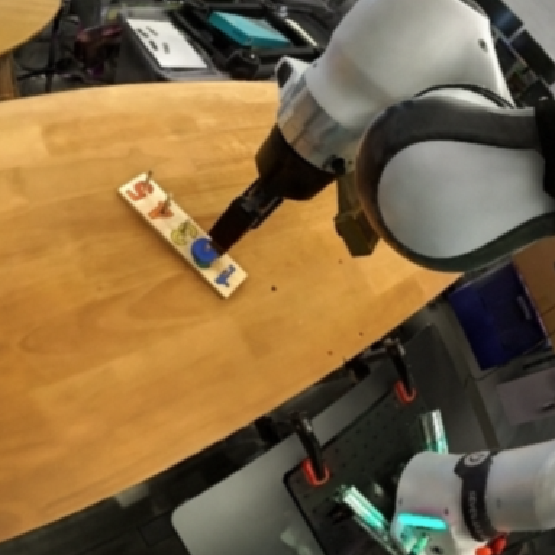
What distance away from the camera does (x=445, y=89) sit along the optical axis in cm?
20.7

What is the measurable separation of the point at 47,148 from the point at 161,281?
0.882 feet

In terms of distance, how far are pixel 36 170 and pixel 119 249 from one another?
17.4 cm

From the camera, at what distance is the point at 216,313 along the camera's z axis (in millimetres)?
518

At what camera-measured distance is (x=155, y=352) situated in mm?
453

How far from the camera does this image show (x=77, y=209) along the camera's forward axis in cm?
47.1

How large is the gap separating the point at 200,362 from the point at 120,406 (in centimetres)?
11.6

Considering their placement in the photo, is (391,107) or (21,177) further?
(21,177)

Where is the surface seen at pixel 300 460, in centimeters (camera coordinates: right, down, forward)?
(3.7, 24.6, 48.9)

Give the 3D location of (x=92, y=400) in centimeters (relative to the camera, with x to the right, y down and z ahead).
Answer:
(-20.6, 14.1, 38.9)

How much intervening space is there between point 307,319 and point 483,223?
17.18 inches

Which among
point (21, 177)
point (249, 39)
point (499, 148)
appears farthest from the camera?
point (249, 39)

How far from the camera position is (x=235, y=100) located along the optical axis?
0.732 metres

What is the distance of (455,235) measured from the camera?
0.586 feet

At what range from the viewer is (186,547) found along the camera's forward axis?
0.369 metres

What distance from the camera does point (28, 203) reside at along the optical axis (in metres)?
0.435

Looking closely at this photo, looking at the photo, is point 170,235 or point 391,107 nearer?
point 391,107
